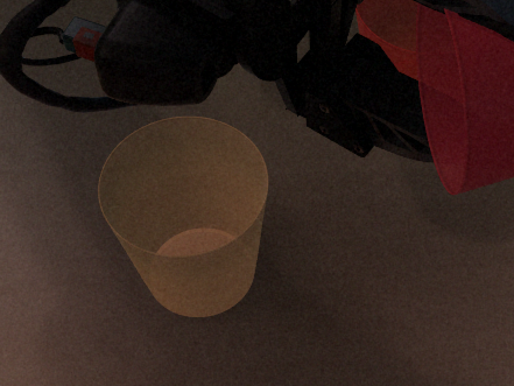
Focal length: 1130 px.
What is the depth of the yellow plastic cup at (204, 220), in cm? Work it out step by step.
Real span ≈ 9.6 cm
Edge pixels: (145, 126), (248, 291)
Apparent span = √((248 − 145)² + (291 − 126)²) = 195 px
Depth = focal length × real span / apparent span = 1130 × 9.6 / 195 = 55.6 cm
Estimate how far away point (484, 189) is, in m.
0.621
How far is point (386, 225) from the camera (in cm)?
60.7
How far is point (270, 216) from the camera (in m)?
0.607
